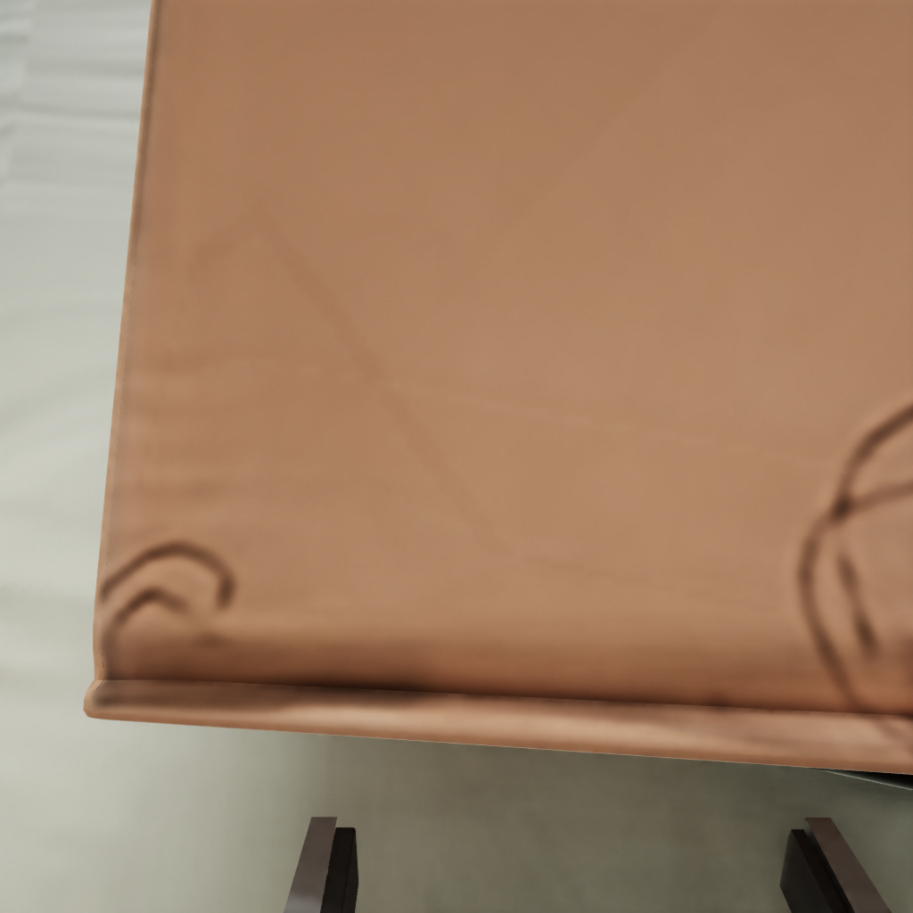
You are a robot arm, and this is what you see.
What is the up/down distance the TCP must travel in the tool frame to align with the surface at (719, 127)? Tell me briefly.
Approximately 108 mm up.
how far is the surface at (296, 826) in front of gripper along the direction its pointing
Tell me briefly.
62 mm or so.
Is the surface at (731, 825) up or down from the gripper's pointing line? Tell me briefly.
Shift down.
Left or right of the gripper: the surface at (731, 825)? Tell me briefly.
It's right for the surface at (731, 825).
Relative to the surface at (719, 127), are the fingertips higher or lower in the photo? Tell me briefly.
In the photo, the fingertips appear lower than the surface at (719, 127).
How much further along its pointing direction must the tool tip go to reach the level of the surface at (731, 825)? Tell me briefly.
It's 42 mm.
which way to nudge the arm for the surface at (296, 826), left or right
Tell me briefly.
Left!
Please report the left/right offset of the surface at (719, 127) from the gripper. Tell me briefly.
17 mm to the right, more or less.
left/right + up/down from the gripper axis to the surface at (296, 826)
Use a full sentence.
It's 60 mm to the left and 60 mm down in the gripper's frame.
